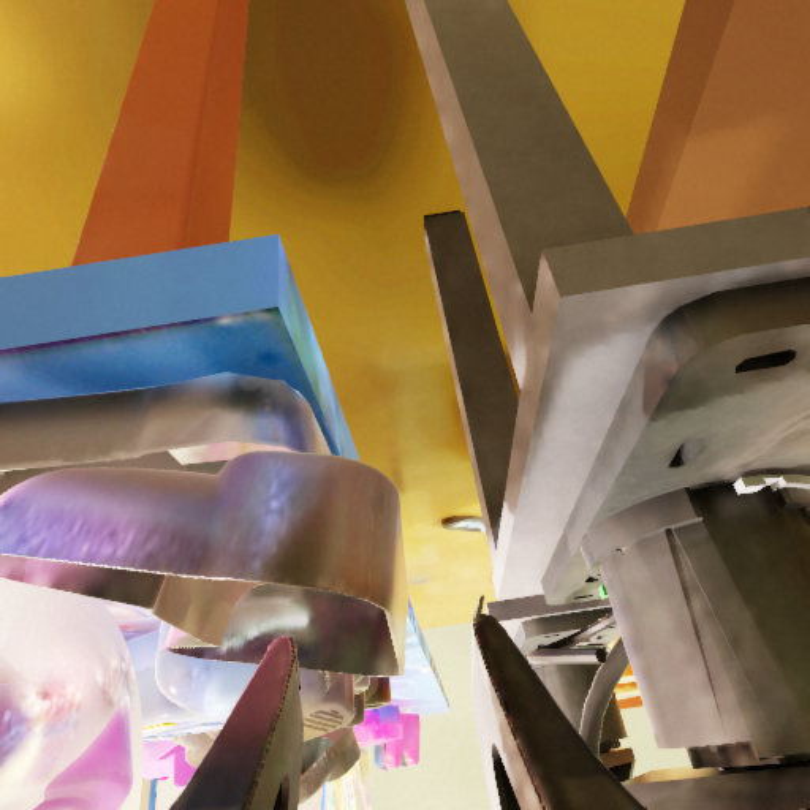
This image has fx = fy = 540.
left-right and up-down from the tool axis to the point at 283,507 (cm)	left 1.7, up 2.6
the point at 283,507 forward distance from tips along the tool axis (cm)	0.9
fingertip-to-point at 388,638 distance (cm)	8.7
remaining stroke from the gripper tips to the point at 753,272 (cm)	2.3
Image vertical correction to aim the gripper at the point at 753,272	up
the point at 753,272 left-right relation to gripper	right
